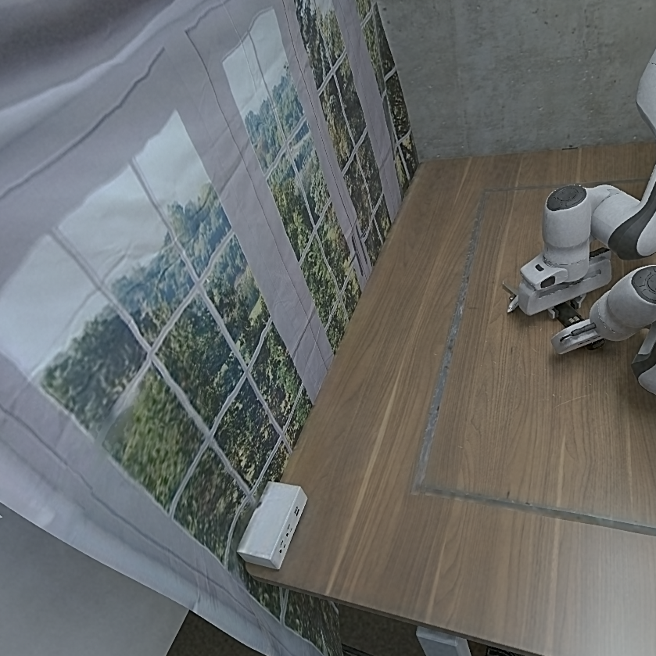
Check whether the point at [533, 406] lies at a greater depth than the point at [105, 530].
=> yes
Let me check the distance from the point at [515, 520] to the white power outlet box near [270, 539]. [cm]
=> Around 41.9 centimetres.
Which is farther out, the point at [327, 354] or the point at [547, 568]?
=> The point at [327, 354].
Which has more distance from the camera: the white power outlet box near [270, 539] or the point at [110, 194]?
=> The farther one is the white power outlet box near [270, 539].
